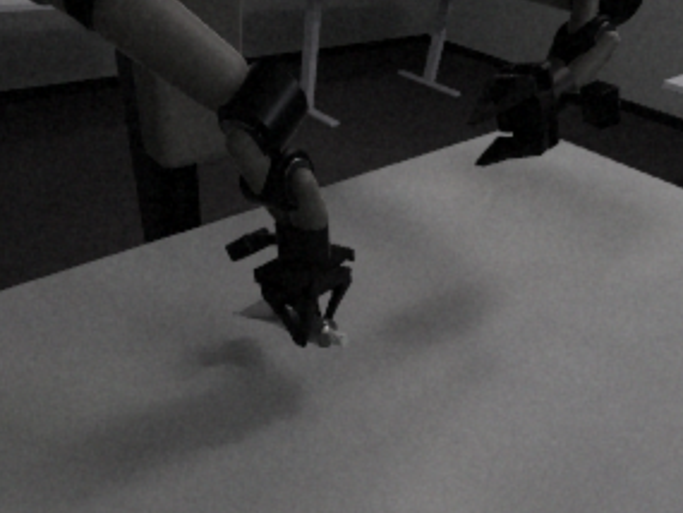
[INFO] depth of the spot at (274, 471): 51.4 cm
[INFO] the spot at (331, 324) camera depth: 57.3 cm
[INFO] lens-to-spot at (677, 238) distance: 106.8 cm
[INFO] depth to the spot at (109, 413): 54.4 cm
